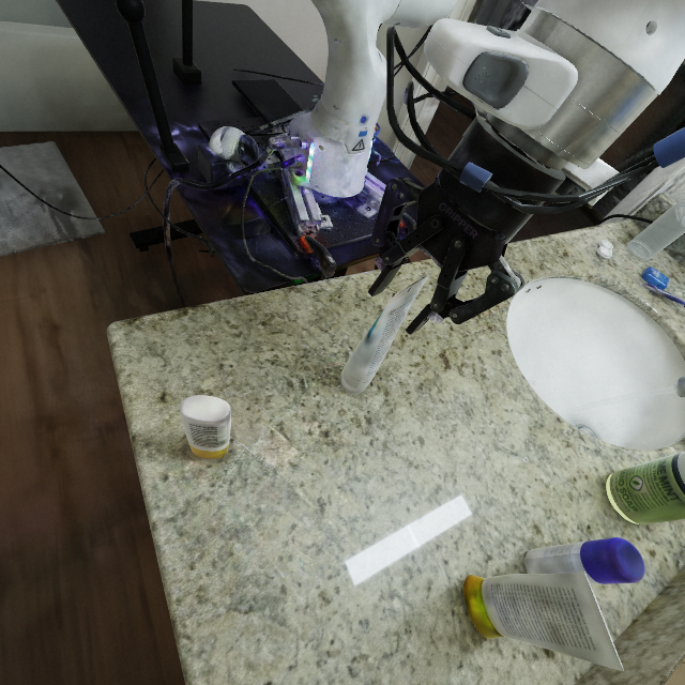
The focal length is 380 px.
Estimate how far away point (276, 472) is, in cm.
41.0
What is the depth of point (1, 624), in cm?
88.6
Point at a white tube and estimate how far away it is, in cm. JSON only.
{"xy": [545, 598], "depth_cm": 30.5}
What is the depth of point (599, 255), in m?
0.81
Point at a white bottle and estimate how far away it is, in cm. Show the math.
Pixel: (199, 413)
Edge pixels: (183, 423), (230, 423)
Size in pixels = 230 - 183 = 47 px
Real size ≈ 3.9 cm
Distance from the camera = focal length · real size / size in pixels = 380 · 3.9 / 47 = 31.5 cm
